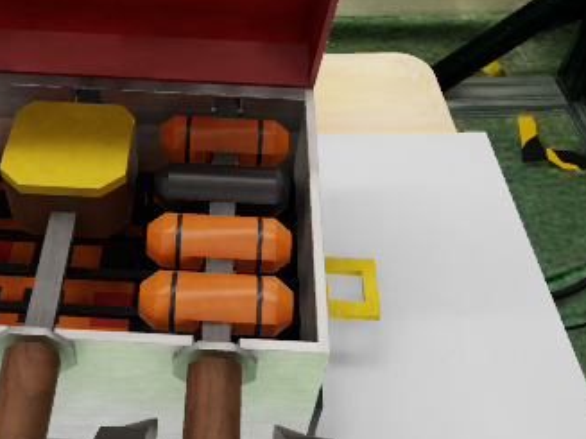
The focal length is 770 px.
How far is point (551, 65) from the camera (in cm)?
146.8
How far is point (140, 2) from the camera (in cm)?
33.4
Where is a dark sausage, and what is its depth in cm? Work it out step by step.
Position in the image: (260, 185)
Edges: (154, 186), (289, 193)
Size in pixels = √((289 − 154)² + (193 − 186)²) = 135 px
Physical size ≈ 5.4 cm
Distance from the camera = focal length × physical size ÷ size in pixels = 770 × 5.4 ÷ 135 = 30.8 cm
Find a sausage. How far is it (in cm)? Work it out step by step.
Position in the image: (174, 235)
Edges: (147, 239), (289, 246)
Size in pixels = √((289 − 147)² + (246 − 239)²) = 142 px
Physical size ≈ 5.3 cm
Distance from the camera = focal length × physical size ÷ size in pixels = 770 × 5.3 ÷ 142 = 28.7 cm
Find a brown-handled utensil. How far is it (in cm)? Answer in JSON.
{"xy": [70, 174], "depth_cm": 28.9}
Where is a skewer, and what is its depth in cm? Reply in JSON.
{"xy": [212, 361], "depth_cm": 24.9}
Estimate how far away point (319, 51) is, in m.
0.309
